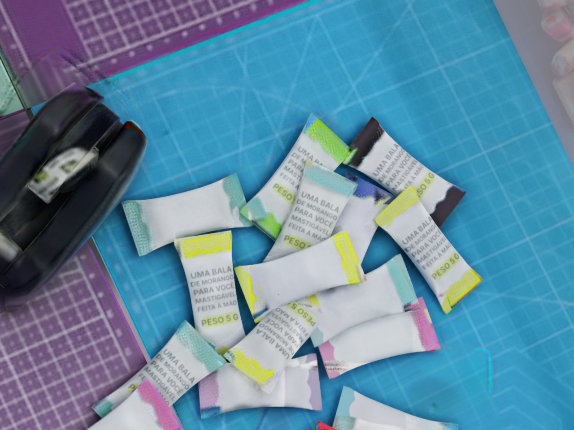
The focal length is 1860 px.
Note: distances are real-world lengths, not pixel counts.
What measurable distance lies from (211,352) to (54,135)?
126mm

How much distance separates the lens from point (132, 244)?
0.89m

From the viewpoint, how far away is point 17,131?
34.84 inches

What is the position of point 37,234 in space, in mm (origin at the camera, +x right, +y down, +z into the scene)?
(-116, 9, 862)

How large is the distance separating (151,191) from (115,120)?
6.1cm

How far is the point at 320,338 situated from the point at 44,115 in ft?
0.56

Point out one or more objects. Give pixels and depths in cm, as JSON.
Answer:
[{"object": "black tape dispenser", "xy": [38, 206], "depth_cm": 86.5}, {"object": "wrapped sweet", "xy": [286, 284], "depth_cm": 88.6}]

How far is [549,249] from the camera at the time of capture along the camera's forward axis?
3.113 ft

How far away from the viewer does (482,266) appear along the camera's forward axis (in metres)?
0.94

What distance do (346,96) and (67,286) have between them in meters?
0.18

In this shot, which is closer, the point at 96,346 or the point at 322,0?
the point at 96,346

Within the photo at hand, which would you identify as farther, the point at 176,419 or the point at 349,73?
the point at 349,73

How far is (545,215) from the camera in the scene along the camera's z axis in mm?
953

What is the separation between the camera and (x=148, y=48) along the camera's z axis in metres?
0.92

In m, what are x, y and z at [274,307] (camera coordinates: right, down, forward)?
(-0.006, 0.044, 0.887)

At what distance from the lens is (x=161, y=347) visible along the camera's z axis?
0.88m

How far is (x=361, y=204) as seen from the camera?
914mm

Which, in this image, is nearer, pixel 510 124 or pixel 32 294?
pixel 32 294
